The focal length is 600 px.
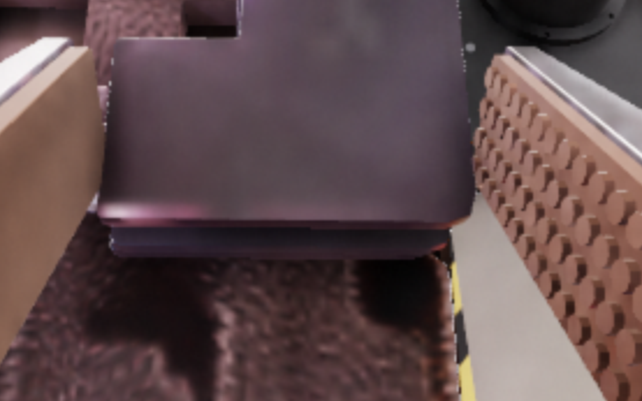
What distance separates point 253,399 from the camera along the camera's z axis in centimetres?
10.1

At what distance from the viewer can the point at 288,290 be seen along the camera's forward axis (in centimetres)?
10.9

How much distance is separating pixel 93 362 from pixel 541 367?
1.017 metres

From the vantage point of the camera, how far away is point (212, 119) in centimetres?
9.8

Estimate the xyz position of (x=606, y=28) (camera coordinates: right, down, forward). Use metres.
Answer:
(0.356, -0.213, 0.791)

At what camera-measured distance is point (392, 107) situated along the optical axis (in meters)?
0.101

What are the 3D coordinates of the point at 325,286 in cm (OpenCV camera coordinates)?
(0.1, 1.6, 11.0)

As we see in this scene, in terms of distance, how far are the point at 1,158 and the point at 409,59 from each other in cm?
6.8

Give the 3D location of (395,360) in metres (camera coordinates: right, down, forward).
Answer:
(0.013, 0.028, 0.106)

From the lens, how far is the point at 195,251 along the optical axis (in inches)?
4.10

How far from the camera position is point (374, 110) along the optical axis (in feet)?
0.329

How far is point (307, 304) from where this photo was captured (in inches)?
4.25

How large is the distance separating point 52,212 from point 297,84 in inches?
1.79

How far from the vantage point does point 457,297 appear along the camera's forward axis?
1.033 metres

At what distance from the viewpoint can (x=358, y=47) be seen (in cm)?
10.4
